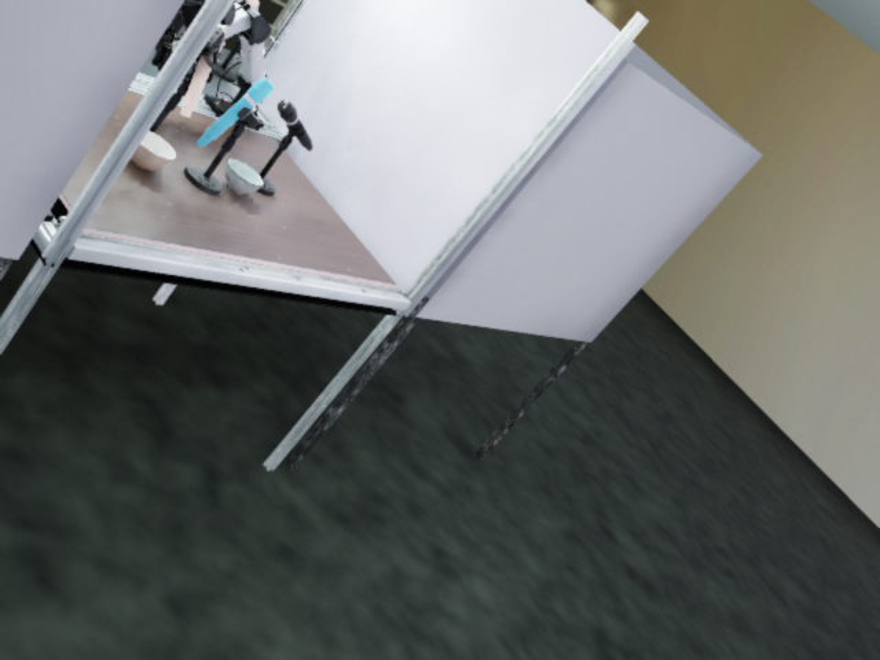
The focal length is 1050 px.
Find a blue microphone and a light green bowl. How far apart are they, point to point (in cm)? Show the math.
Blue microphone: pixel (252, 99), depth ≈ 258.0 cm
Light green bowl: pixel (237, 169), depth ≈ 282.3 cm
Difference across the image ≈ 16.0 cm
Depth difference = 282.3 − 258.0 = 24.3 cm
Straight-line distance = √(difference across the image² + depth difference²) = √(16.0² + 24.3²) = 29.1 cm
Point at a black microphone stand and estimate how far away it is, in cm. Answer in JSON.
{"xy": [267, 191], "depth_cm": 291.3}
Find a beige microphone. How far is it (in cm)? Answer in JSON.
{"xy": [195, 91], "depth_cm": 255.9}
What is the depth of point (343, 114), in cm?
330.4
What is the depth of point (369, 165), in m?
3.235
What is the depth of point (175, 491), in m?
2.942
